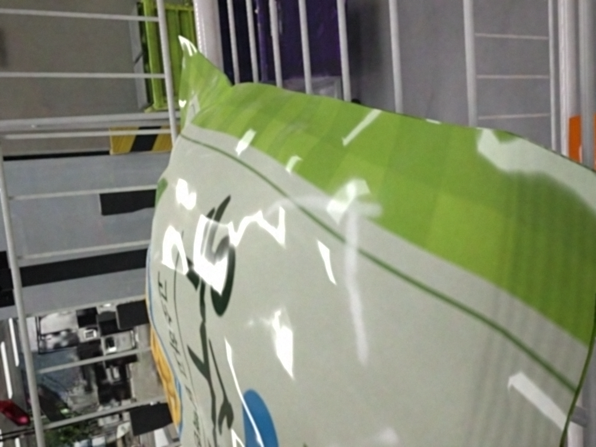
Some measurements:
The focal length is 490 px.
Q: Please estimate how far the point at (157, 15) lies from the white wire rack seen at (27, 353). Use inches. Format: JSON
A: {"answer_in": 57.1}
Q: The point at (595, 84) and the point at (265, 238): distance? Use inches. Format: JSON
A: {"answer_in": 41.9}
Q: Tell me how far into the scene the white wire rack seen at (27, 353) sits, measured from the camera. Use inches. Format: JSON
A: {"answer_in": 8.5}
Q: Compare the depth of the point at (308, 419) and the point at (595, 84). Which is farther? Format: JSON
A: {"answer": "point at (595, 84)"}
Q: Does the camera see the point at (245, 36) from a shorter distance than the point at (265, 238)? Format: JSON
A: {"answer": false}
